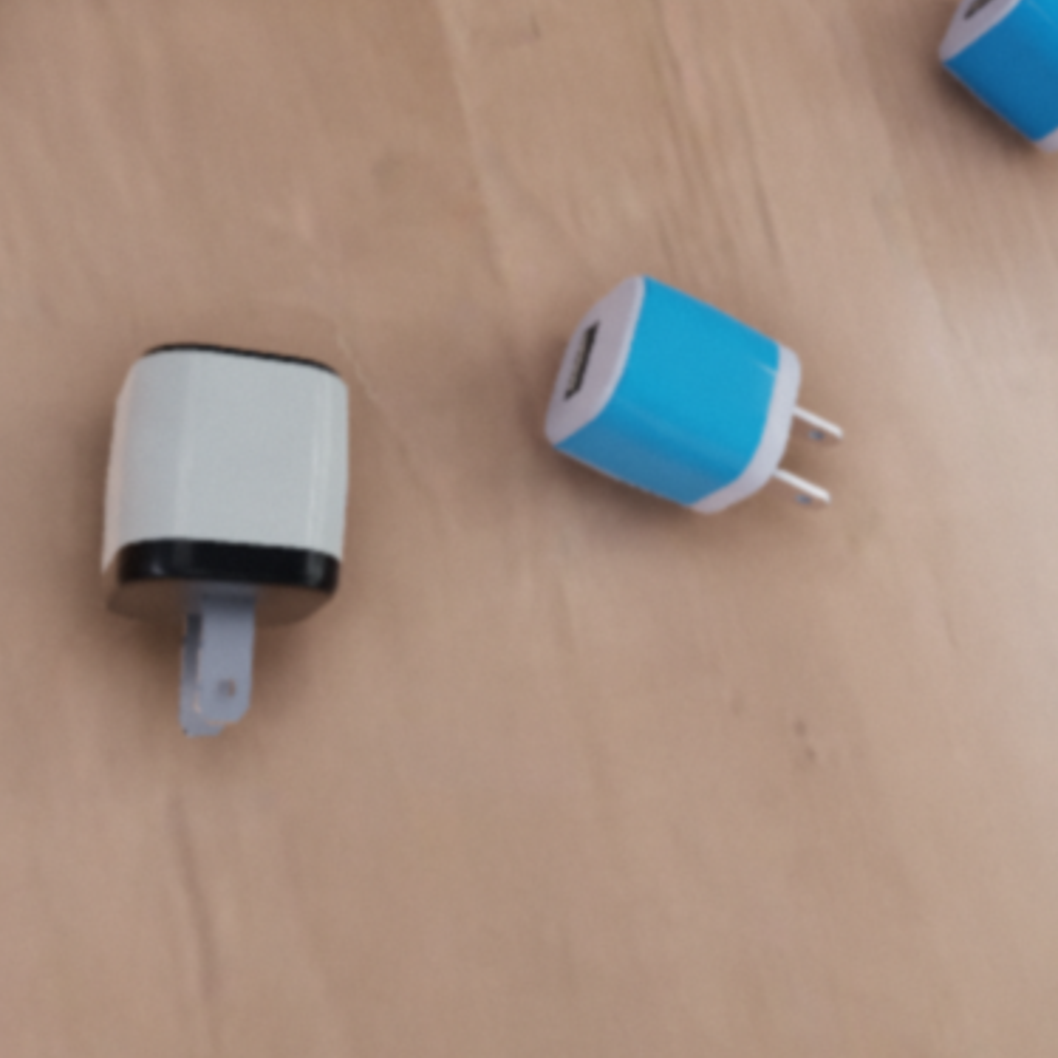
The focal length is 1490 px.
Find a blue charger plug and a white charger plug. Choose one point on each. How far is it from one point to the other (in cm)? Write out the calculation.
Blue charger plug: at (669, 360), depth ≈ 23.3 cm
White charger plug: at (213, 471), depth ≈ 19.1 cm
Difference across the image ≈ 5.9 cm
Depth difference = 23.3 - 19.1 = 4.2 cm
Straight-line distance = sqrt(difference across the image^2 + depth difference^2) = sqrt(5.9^2 + 4.2^2) = 7.2 cm
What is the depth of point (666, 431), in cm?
23.3
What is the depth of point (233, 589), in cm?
19.3
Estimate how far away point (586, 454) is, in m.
0.242
